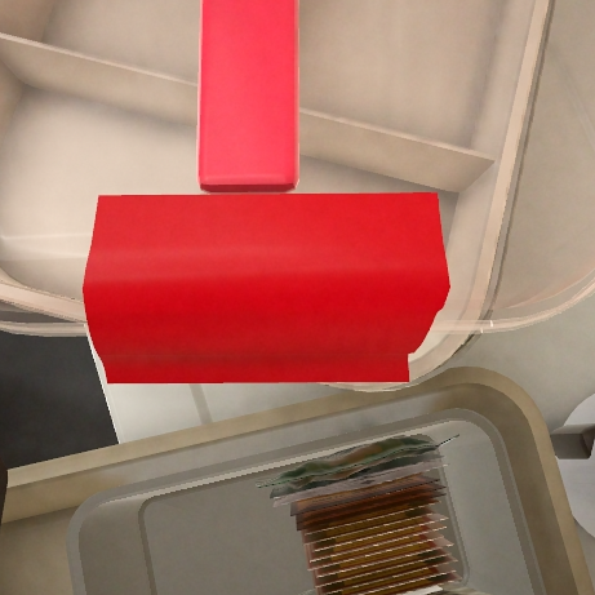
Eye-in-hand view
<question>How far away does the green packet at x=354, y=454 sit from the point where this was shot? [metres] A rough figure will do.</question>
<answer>0.26 metres</answer>
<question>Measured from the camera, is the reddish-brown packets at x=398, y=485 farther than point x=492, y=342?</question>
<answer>no</answer>
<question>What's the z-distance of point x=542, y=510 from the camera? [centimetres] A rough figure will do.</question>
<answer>26 centimetres</answer>
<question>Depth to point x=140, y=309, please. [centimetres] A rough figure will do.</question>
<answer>15 centimetres</answer>
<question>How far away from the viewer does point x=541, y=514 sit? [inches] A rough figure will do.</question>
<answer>10 inches</answer>
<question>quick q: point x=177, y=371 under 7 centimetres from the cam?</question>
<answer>no</answer>
